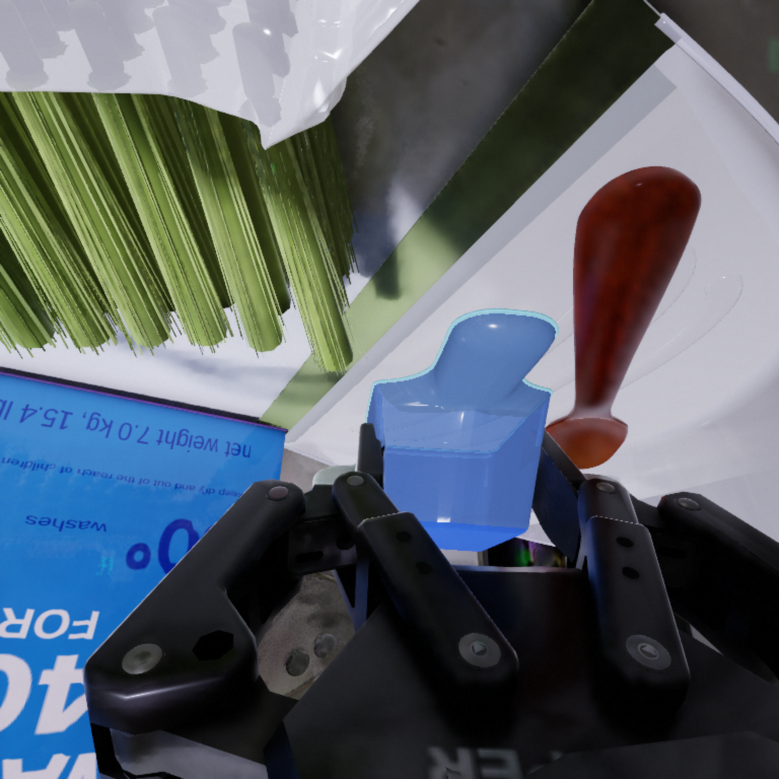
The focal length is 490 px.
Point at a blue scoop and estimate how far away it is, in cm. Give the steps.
Location: (443, 434)
Endpoints: (367, 409), (542, 440)
Size in the image = sqrt((542 - 367)^2 + (440 - 409)^2) = 178 px
Actual size: about 5.7 cm
Distance from the camera = focal length * actual size / size in the image = 490 * 5.7 / 178 = 15.7 cm
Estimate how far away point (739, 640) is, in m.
0.105
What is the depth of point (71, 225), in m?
0.078
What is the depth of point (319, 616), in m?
0.437
